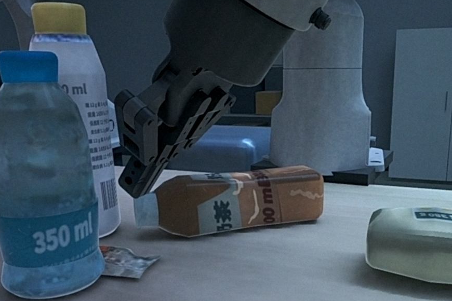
(1) Can the hand, opened 0.029 m, get around the brown bottle at (278, 190)? Write 1 for yes and 0 for no.
Solution: 0
(2) What's the physical length of the brown bottle at (278, 190)? Use metres. A rough figure will do. Reply in plain English.
Solution: Estimated 0.16 m.
(3) Check which of the brown bottle at (278, 190) and the pale blue bottle at (23, 146) is farther from the camera. Reply in plain English.
Solution: I'd go with the brown bottle.
